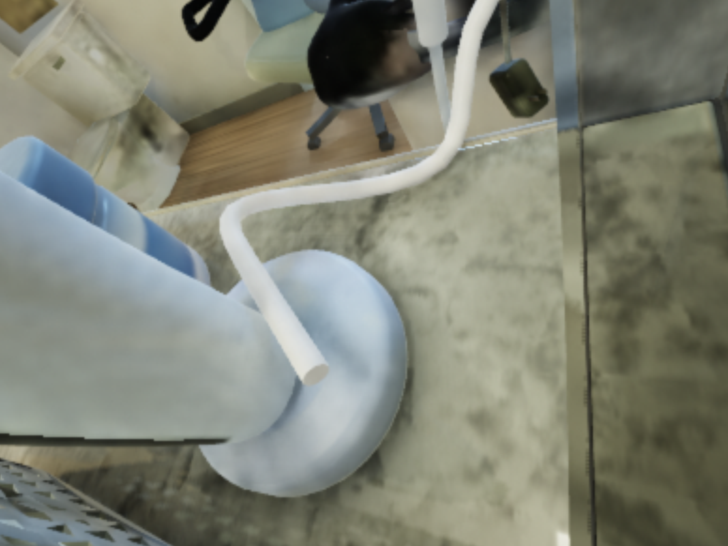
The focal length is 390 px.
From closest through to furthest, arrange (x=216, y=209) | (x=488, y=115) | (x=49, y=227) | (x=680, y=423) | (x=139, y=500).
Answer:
(x=49, y=227), (x=680, y=423), (x=139, y=500), (x=216, y=209), (x=488, y=115)

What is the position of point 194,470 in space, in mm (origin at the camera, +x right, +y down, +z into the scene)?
(-41, 46, 87)

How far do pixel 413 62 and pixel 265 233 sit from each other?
55.8 centimetres

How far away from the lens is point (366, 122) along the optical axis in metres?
1.465

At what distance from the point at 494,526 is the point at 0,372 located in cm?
6.5

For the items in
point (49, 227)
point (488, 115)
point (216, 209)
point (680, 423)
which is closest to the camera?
point (49, 227)

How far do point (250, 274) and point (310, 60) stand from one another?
66.2 cm

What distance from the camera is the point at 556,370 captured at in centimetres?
6.6

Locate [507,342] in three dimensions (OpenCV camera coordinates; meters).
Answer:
(0.024, 0.012, 0.071)

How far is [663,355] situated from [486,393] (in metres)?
0.025

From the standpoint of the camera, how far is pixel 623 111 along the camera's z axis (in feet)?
0.266

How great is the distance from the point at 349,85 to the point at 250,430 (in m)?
0.667

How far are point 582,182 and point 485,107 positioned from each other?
2.198ft

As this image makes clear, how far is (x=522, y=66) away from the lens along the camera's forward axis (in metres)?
0.447

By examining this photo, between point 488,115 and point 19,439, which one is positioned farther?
point 488,115

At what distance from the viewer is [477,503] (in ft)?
0.203

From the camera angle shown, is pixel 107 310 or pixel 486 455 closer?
pixel 107 310

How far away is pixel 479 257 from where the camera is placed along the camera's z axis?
0.266ft

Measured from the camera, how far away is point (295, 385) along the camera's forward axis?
70 millimetres

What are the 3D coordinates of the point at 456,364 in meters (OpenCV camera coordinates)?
(0.016, 0.017, 0.073)

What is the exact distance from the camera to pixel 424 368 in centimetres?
7.5

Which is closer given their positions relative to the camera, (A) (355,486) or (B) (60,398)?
(B) (60,398)

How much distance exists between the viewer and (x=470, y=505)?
0.204 ft
